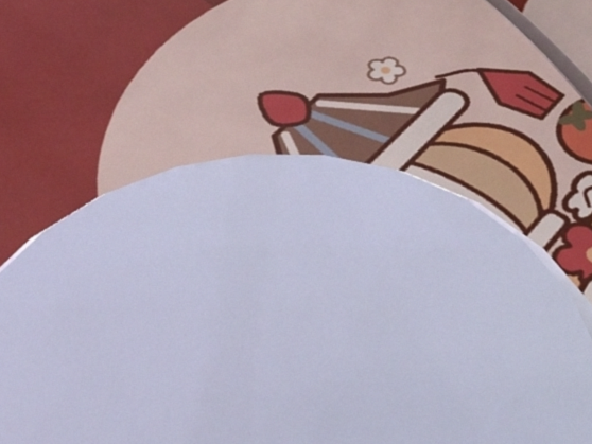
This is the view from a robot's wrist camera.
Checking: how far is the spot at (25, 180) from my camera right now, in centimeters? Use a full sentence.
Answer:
From where the picture was taken, the spot at (25, 180) is about 28.0 centimeters away.
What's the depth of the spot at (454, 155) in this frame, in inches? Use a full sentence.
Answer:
Measured from the camera, the spot at (454, 155) is 11.1 inches away.
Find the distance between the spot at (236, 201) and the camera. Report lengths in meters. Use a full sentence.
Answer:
The spot at (236, 201) lies at roughly 0.057 meters from the camera.
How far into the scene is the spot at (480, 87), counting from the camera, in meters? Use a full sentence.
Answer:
The estimated depth of the spot at (480, 87) from the camera is 0.296 meters.
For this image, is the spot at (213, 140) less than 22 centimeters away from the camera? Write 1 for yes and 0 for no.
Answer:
0
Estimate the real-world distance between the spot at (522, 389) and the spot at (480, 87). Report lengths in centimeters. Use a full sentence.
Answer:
Taking depth into account, the spot at (522, 389) and the spot at (480, 87) are 25.4 centimeters apart.
